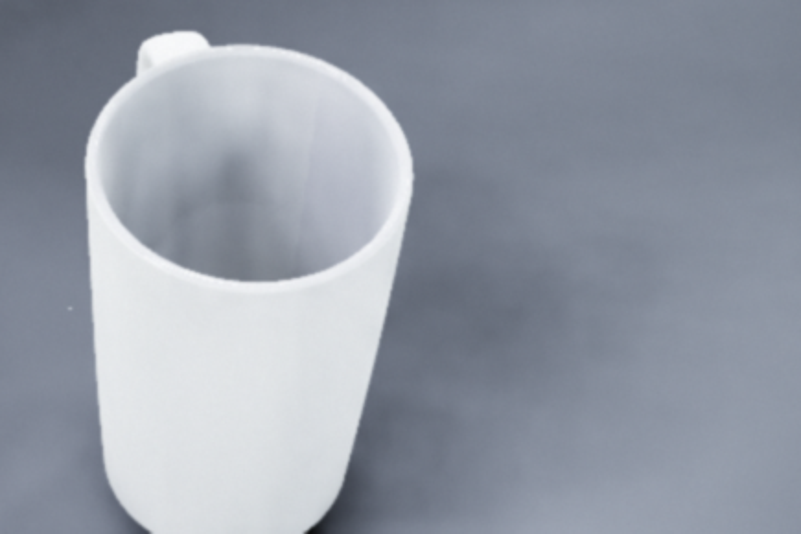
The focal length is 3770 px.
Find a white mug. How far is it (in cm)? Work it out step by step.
Pixel: (245, 194)
Opposite edges: (92, 282), (391, 282)
Size in pixels = 391 − 92 = 299 px
Actual size ≈ 7.8 cm
Distance from the camera = focal length × actual size ÷ size in pixels = 3770 × 7.8 ÷ 299 = 98.3 cm
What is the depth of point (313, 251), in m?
1.046
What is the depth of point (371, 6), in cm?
119.2
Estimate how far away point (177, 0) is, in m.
1.188
